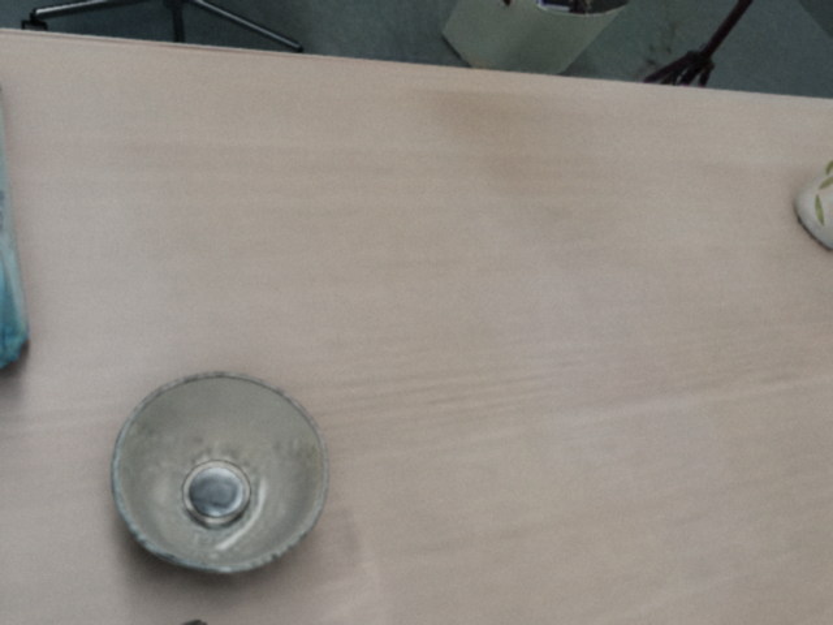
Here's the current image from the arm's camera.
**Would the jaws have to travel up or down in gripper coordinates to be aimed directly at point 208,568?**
down

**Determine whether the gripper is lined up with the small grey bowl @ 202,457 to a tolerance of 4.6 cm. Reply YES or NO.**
NO

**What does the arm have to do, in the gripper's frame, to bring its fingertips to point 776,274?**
25.2 cm to the right, 6.0 cm down, 33.7 cm forward

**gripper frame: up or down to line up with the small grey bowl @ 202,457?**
down

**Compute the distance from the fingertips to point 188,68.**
34.6 cm

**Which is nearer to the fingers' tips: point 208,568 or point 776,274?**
point 208,568

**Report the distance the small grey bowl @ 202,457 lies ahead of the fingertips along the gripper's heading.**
11.4 cm

